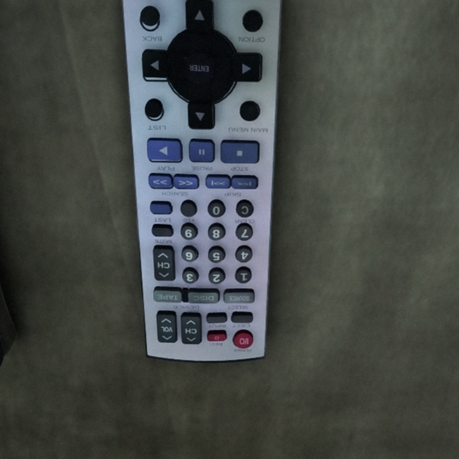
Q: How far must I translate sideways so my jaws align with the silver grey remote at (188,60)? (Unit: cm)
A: 1.7 cm left, more or less.
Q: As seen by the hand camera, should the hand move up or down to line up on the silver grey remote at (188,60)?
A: Looks like up.
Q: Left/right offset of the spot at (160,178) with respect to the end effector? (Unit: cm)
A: Roughly 2.9 cm left.
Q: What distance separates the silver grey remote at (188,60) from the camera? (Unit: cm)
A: Somewhere near 13.9 cm.
